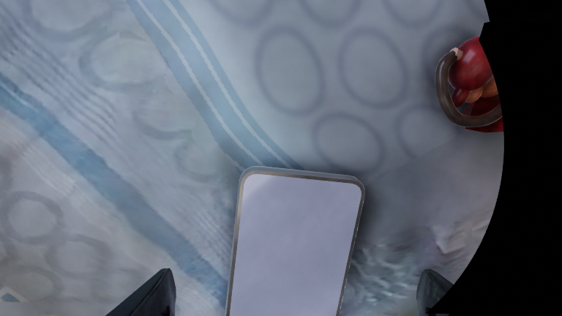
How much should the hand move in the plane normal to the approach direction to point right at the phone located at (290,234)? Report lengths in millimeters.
Right: 1 millimeter, then down: 34 millimeters

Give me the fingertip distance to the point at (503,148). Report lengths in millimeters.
169 millimeters

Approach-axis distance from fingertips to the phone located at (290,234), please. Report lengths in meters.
0.065 meters

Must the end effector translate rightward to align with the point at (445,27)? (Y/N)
Y

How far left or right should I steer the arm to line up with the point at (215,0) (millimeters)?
Left: 38 millimeters

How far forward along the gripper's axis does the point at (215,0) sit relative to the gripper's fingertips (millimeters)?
94 millimeters

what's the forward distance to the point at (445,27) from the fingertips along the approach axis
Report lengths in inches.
4.1 inches

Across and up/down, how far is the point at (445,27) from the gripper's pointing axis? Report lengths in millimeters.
Right: 86 millimeters, up: 79 millimeters

